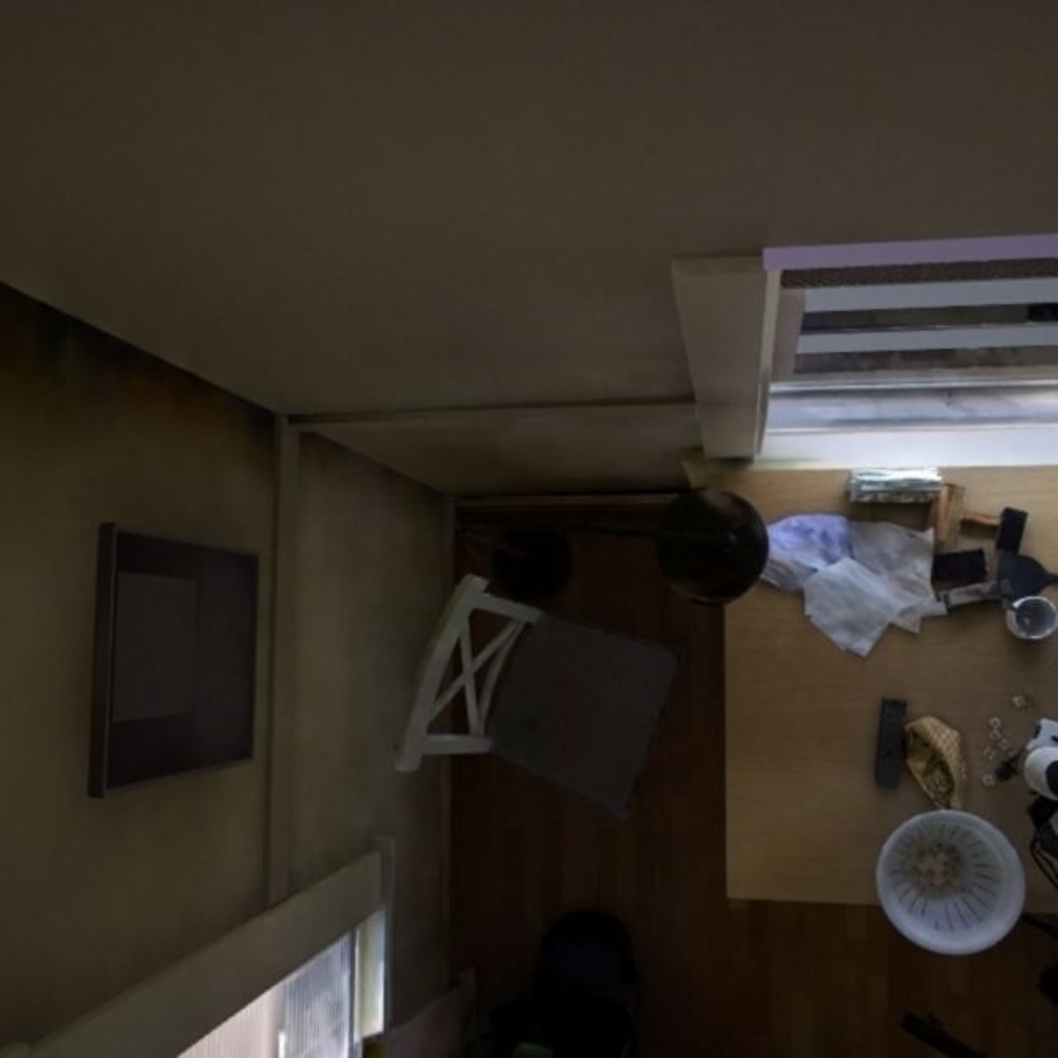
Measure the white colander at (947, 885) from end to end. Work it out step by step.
Actual size ≈ 26.4 cm
Opposite edges: (901, 932), (1000, 833)
Size in the image = √((1000 − 901)² + (932 − 833)²) = 140 px
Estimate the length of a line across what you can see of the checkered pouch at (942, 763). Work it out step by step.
Actual size ≈ 11.0 cm
Opposite edges: (907, 769), (963, 760)
Size in the image = √((963 − 907)² + (769 − 760)²) = 57 px
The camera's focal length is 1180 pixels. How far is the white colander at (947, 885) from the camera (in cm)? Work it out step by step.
Distance = focal length × actual size ÷ size in the image = 1180 × 26.4 ÷ 140 = 222.5 cm
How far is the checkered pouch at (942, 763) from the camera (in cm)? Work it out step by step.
Distance = focal length × actual size ÷ size in the image = 1180 × 11.0 ÷ 57 = 227.7 cm
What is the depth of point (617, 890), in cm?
324.0
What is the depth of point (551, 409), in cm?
207.1
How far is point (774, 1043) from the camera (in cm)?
313.2
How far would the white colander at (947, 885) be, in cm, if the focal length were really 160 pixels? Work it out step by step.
Distance = focal length × actual size ÷ size in the image = 160 × 26.4 ÷ 140 = 30.2 cm
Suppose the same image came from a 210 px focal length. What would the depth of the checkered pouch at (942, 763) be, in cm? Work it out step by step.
Distance = focal length × actual size ÷ size in the image = 210 × 11.0 ÷ 57 = 40.5 cm
